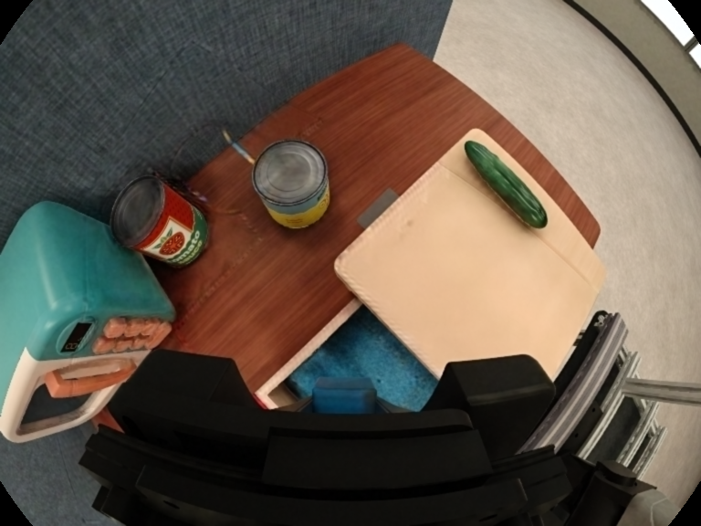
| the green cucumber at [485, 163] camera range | 0.15m |
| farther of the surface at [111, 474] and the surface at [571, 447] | the surface at [571, 447] |
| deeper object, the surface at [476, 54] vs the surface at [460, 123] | the surface at [476, 54] |
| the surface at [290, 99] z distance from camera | 0.30m |
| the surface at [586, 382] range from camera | 0.23m |
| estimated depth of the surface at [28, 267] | 0.10m |
